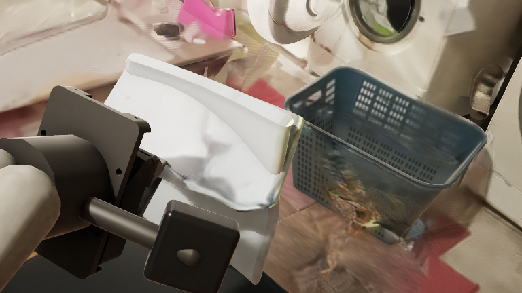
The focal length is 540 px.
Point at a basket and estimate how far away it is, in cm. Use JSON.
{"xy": [366, 119], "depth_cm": 190.5}
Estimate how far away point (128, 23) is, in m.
1.742
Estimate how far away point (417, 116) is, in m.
1.796
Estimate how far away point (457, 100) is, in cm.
214.1
